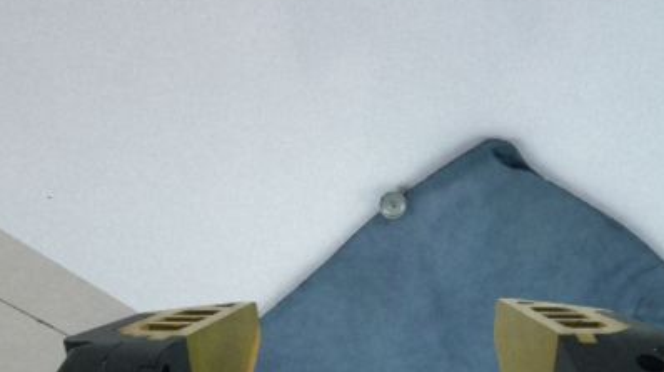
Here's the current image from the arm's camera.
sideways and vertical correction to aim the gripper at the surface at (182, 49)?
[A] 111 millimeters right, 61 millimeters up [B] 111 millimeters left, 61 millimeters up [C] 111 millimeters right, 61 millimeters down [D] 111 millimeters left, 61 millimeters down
[B]
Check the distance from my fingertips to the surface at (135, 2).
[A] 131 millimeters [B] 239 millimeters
[B]
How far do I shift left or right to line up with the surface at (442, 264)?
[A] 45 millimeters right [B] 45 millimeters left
[A]
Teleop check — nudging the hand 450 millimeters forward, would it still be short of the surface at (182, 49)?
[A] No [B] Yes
[A]
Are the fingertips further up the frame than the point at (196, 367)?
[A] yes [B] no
[A]
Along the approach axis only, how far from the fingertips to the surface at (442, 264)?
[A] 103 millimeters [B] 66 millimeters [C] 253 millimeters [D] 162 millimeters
[C]
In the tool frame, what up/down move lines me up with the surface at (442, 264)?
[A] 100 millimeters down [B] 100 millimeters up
[A]
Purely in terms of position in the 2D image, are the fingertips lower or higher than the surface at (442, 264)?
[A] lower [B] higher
[A]
